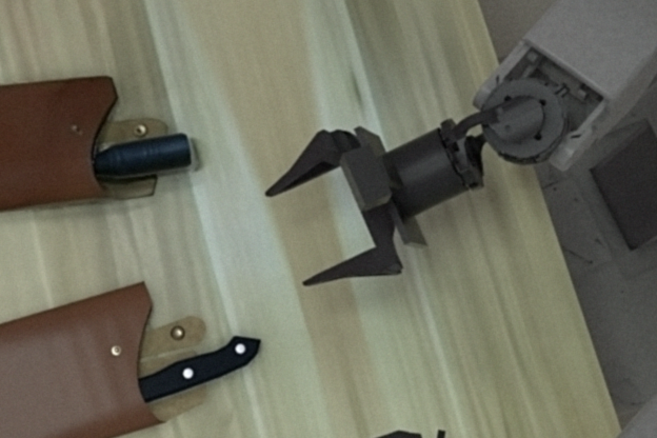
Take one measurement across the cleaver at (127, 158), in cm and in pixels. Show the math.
Actual size ≈ 8.5 cm
Endpoints: (93, 165), (191, 148)
Size in pixels = √((191 − 93)² + (165 − 148)²) = 99 px
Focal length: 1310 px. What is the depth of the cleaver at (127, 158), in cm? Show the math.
Depth = focal length × actual size / size in pixels = 1310 × 8.5 / 99 = 112.5 cm
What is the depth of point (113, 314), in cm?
111.4
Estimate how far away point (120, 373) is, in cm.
109.9
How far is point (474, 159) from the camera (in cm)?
107.5
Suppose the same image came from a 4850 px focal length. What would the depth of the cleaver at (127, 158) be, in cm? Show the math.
Depth = focal length × actual size / size in pixels = 4850 × 8.5 / 99 = 416.4 cm
